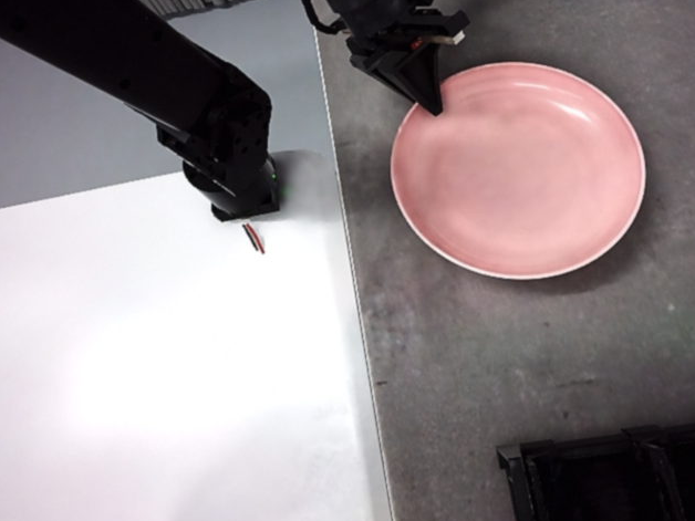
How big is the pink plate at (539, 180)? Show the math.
True span ≈ 19.9 cm
Opposite edges: (390, 170), (645, 170)
Span in pixels = 645 − 390 = 255 px
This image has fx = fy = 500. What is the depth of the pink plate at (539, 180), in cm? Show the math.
Distance = focal length × true span / span in pixels = 500 × 19.9 / 255 = 39.0 cm
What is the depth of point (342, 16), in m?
0.378
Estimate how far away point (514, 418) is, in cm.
38.1
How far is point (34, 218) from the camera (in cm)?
47.7
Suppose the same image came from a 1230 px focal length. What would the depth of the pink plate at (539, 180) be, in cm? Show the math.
Distance = focal length × true span / span in pixels = 1230 × 19.9 / 255 = 96.0 cm
